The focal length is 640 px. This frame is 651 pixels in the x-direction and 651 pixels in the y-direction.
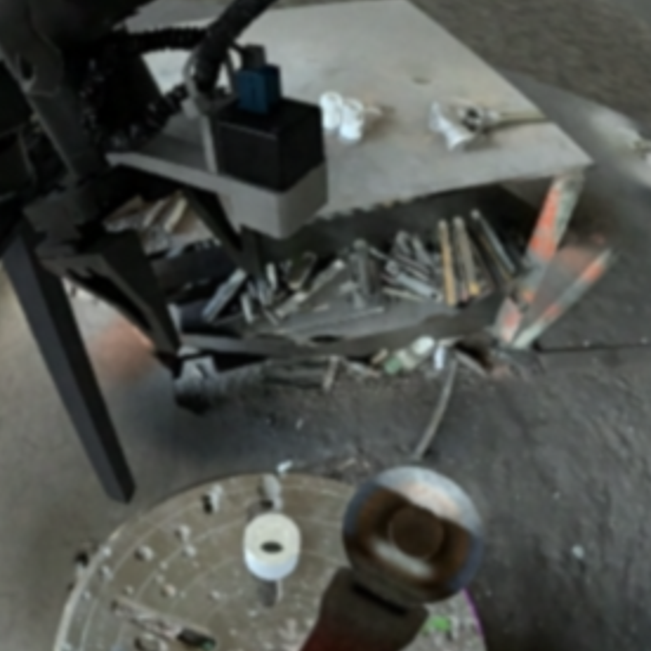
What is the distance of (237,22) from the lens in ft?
0.618

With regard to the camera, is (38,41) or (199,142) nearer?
(38,41)

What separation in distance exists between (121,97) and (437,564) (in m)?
0.286

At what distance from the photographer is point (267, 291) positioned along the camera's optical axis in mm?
1125

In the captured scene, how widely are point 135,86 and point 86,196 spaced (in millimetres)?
59

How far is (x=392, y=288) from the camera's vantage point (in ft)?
3.778

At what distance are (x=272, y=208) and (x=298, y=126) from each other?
0.108 feet

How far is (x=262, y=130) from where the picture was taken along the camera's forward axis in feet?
0.708

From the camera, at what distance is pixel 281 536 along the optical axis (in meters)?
0.390

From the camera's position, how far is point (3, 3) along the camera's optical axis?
16.9 centimetres

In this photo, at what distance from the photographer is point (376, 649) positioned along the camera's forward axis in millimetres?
315

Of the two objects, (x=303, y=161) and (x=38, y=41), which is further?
(x=303, y=161)

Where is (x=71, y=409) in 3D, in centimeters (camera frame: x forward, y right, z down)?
(87.4, -36.9, 11.7)

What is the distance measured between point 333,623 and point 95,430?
26.83 inches

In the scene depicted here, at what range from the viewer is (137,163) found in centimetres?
25.4

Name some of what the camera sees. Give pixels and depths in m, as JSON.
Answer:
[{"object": "white cylinder", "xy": [267, 546], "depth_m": 0.400}, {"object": "red angle grinder", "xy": [404, 560], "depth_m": 0.334}]

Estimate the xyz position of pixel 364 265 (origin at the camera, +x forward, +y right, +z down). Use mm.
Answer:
(1172, 72, -111)
